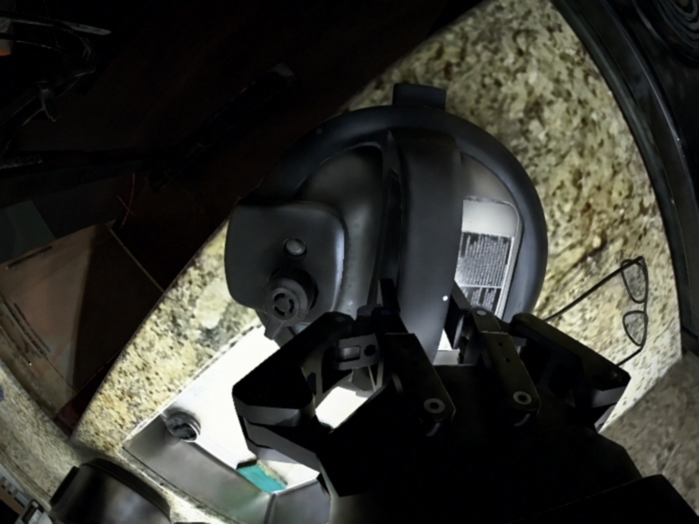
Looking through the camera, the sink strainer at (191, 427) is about 542mm away.
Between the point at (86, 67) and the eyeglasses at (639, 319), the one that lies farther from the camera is the eyeglasses at (639, 319).
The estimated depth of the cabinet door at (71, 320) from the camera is 686mm.
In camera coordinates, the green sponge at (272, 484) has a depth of 597mm.
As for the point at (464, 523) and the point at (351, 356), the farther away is the point at (351, 356).
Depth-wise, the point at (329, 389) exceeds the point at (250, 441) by 32mm.
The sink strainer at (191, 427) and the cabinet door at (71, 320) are 560mm apart.
